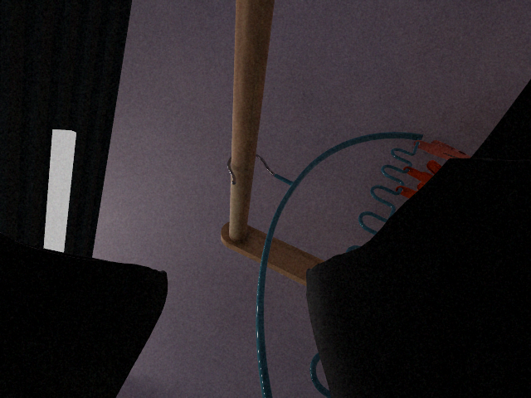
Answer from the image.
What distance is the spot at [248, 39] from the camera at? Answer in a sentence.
The distance between the lens and the spot at [248, 39] is 18.2 centimeters.

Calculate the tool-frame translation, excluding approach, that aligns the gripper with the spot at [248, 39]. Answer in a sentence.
It's 0.1 centimeters left and 10.2 centimeters up in the gripper's frame.

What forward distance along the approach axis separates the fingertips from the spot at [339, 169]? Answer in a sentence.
For the fingertips to be even with the spot at [339, 169], the arm must advance 37.4 centimeters.

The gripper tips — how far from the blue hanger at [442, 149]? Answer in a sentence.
Right now, the blue hanger at [442, 149] is 38.1 centimeters from the gripper tips.

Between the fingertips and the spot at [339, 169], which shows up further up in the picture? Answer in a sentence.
The spot at [339, 169] is further up in the picture.

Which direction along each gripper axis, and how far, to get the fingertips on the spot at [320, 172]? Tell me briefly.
Move 11.8 centimeters right, 6.9 centimeters down and 38.4 centimeters forward.

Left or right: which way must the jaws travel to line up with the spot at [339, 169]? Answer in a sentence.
To line up with the spot at [339, 169], the gripper must shift right.

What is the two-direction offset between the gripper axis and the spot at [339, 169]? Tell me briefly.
You'd move 15.1 centimeters right and 6.2 centimeters down.

